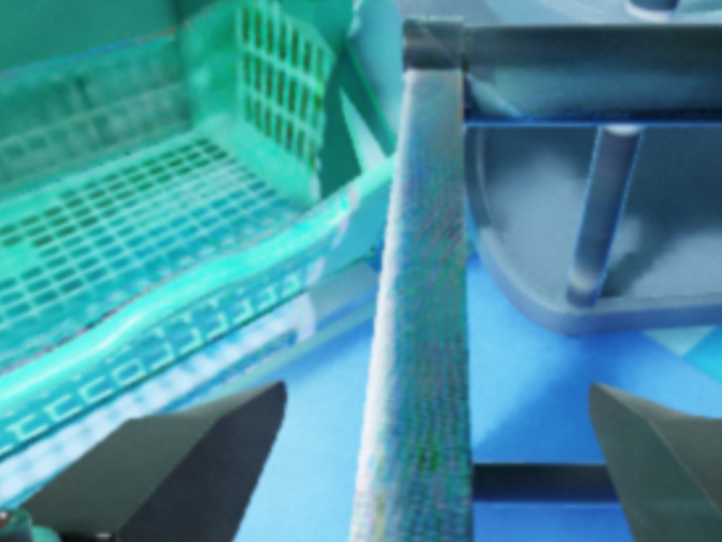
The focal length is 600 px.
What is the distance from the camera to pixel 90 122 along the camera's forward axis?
0.596 meters

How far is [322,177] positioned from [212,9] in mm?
178

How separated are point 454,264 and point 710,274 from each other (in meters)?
0.441

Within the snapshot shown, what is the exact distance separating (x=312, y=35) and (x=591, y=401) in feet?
1.151

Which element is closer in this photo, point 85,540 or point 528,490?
point 85,540

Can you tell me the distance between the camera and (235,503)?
0.091 meters

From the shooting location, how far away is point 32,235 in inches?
21.47

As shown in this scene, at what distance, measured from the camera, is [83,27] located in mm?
556

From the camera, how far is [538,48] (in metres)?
0.167

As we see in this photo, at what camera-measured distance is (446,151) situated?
14.0 cm

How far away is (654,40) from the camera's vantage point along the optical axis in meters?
0.163

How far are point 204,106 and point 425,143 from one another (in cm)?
51.3

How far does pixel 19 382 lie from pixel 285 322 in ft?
0.683

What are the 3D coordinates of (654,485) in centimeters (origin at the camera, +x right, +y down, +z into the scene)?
(3.8, 2.8, 7.3)

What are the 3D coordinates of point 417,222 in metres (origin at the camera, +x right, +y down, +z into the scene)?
(0.012, -0.010, 0.122)

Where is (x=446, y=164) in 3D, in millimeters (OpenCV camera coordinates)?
(21, -24, 136)

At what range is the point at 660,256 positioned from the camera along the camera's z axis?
18.88 inches

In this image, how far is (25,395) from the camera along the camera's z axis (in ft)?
1.004

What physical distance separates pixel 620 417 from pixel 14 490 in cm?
43.2
